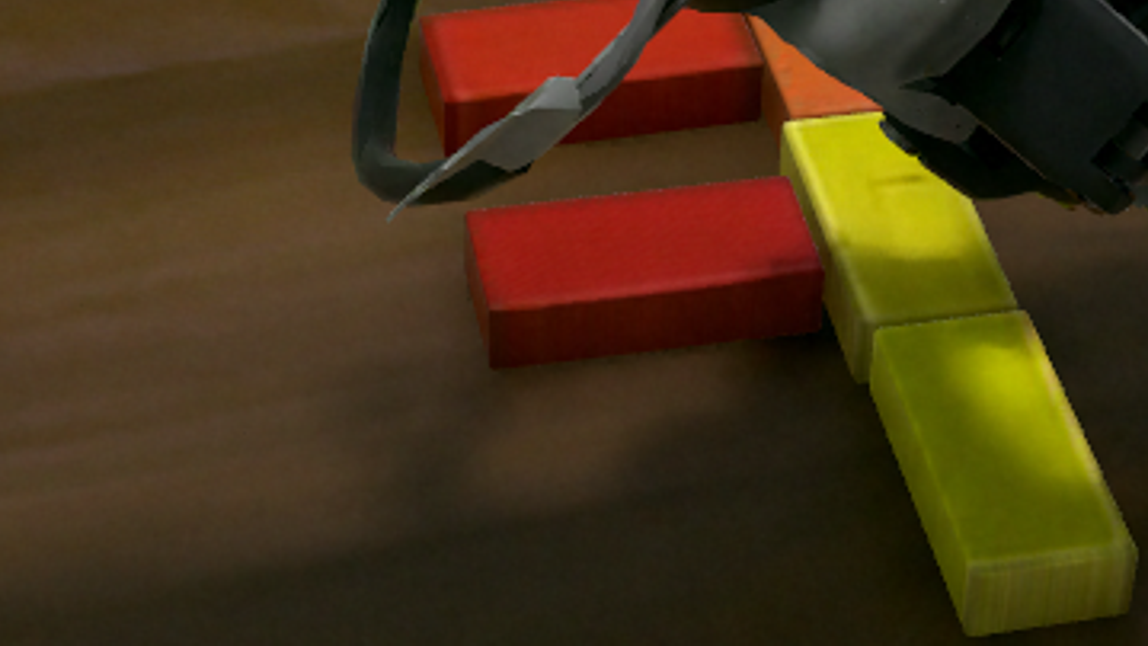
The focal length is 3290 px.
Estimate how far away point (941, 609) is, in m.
0.539
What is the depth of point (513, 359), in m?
0.578
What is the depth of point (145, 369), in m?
0.575
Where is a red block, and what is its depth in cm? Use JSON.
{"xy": [567, 299], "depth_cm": 57.3}
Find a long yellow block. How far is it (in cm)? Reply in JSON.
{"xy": [992, 417], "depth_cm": 55.5}
